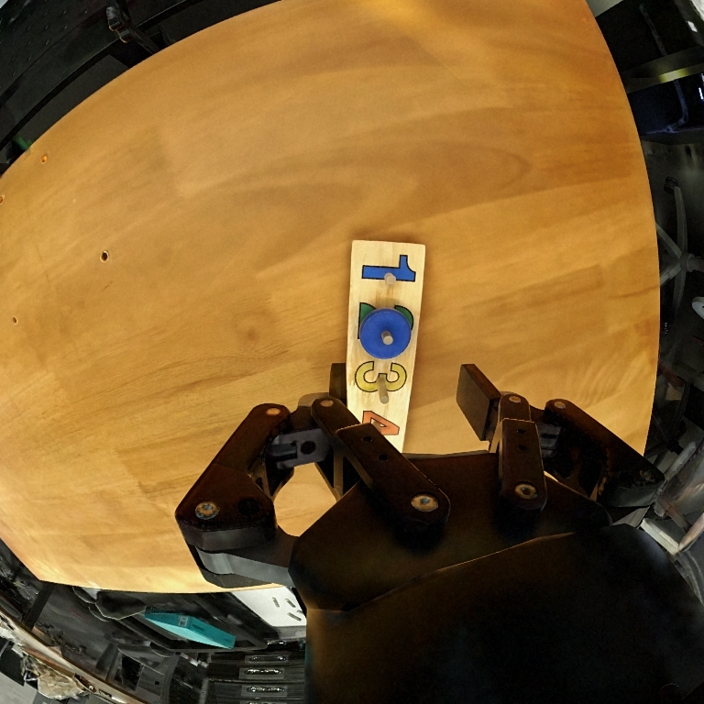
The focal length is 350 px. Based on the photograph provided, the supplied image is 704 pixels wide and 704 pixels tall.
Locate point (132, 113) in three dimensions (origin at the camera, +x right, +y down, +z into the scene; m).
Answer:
(-0.180, -0.196, 0.194)

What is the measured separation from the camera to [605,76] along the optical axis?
0.191m

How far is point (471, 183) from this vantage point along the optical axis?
0.233m

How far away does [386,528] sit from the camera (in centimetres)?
7.0

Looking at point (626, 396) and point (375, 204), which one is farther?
point (626, 396)

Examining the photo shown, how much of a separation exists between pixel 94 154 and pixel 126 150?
36 millimetres

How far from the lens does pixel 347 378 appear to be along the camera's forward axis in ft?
0.888

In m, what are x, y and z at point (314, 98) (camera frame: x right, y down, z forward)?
(-0.027, -0.187, 0.206)

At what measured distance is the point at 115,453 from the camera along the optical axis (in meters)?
0.303

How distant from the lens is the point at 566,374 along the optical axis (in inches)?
11.64

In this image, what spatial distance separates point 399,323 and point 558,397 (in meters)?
0.196

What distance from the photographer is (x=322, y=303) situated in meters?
0.261

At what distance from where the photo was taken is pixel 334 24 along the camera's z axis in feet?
0.597

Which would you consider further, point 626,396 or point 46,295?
point 626,396

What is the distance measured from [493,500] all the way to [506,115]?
280 mm

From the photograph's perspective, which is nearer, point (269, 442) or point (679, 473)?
point (269, 442)

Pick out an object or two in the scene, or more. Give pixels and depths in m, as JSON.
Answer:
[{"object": "blue disk", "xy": [402, 330], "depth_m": 0.248}]

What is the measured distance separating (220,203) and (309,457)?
0.204m
